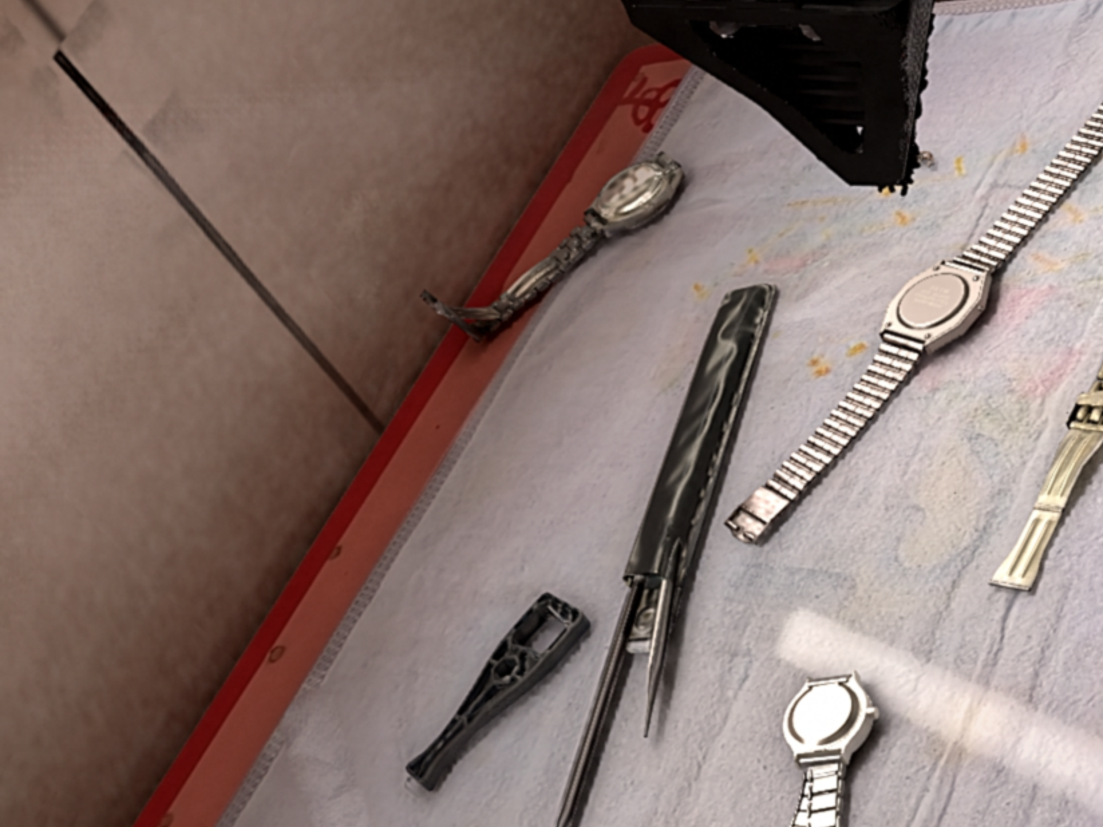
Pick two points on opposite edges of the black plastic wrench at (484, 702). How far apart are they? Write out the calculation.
Physical size ≈ 7.6 cm
Edges: (417, 782), (570, 604)
Size in pixels = √((570 − 417)² + (782 − 604)²) = 235 px
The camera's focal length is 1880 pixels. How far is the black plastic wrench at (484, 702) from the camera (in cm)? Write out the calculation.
Depth = focal length × physical size / size in pixels = 1880 × 7.6 / 235 = 60.8 cm
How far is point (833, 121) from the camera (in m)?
0.43
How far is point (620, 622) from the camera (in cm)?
61.3
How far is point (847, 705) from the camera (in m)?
0.54
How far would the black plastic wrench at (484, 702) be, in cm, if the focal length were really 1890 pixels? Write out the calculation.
Depth = focal length × physical size / size in pixels = 1890 × 7.6 / 235 = 61.1 cm
